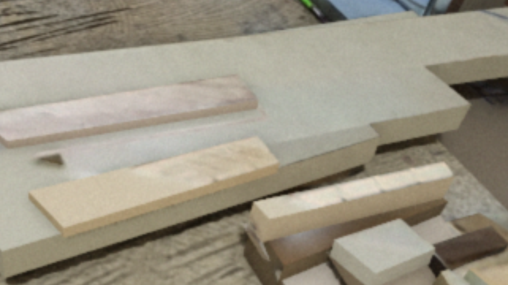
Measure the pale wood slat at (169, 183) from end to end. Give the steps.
True span ≈ 16.1 cm
Opposite edges: (43, 215), (275, 157)
Span in pixels = √((275 - 43)² + (215 - 157)²) = 239 px
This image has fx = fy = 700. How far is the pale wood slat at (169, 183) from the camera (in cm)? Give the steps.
Distance = focal length · true span / span in pixels = 700 · 16.1 / 239 = 47.2 cm
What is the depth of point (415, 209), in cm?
50.6
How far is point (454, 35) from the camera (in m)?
0.655
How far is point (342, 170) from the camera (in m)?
0.541
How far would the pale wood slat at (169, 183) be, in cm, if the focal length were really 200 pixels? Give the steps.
Distance = focal length · true span / span in pixels = 200 · 16.1 / 239 = 13.5 cm
